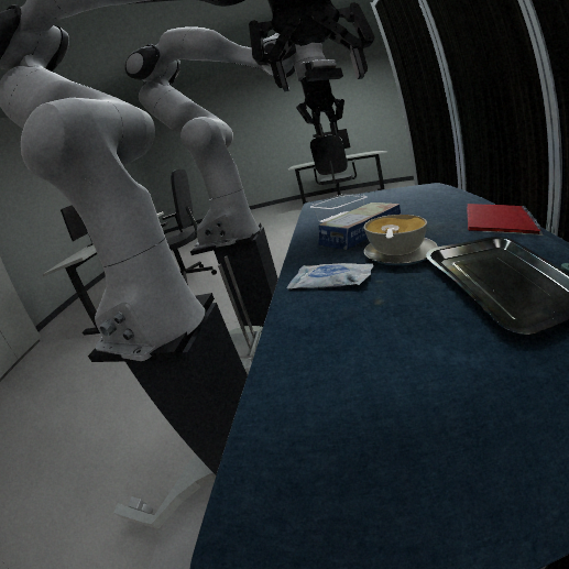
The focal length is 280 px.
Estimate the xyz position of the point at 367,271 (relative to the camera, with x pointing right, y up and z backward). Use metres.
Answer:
(0.135, 0.022, -0.446)

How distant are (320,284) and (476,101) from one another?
895mm

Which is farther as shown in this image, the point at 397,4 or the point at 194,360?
the point at 397,4

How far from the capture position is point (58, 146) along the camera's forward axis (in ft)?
0.703

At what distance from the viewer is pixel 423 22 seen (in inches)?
27.01

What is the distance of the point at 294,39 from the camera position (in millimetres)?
242

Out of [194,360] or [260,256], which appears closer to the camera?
[194,360]

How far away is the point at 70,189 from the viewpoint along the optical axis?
270 millimetres

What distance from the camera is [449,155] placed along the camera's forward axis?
0.958 meters

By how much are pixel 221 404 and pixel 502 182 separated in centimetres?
100.6

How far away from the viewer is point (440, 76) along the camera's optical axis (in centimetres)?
78.1

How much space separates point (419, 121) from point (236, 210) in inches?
41.83

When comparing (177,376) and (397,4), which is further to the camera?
(397,4)

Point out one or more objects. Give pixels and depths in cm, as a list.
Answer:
- red spiral notebook [523,219]: 47.4 cm
- off-white bowl [386,245]: 45.0 cm
- metal tray [522,298]: 27.6 cm

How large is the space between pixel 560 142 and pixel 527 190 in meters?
0.209

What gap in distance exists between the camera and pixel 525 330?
21.6 cm

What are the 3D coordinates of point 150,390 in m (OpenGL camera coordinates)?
(-0.240, -0.189, -0.438)

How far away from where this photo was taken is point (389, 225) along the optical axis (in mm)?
512
